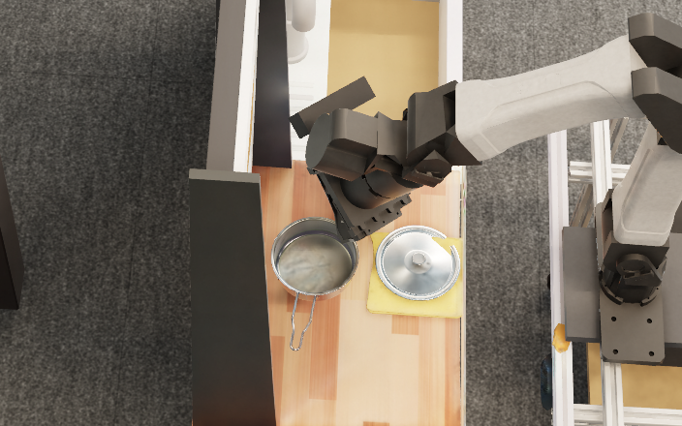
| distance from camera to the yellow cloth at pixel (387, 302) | 1.97 m |
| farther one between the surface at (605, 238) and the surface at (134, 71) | the surface at (134, 71) |
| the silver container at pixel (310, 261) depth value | 1.93 m |
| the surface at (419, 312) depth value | 1.96 m |
